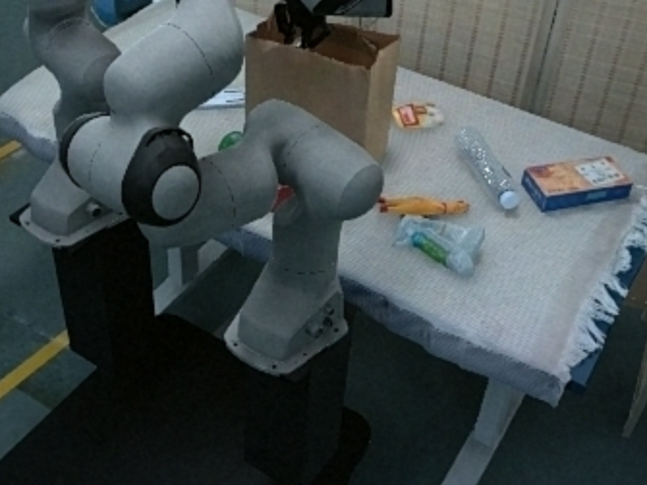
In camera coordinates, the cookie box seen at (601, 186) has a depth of 178 centimetres.
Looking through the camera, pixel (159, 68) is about 101 centimetres away.
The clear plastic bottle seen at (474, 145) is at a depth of 184 centimetres.
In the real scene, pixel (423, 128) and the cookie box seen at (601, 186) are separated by 41 centimetres, point to point.
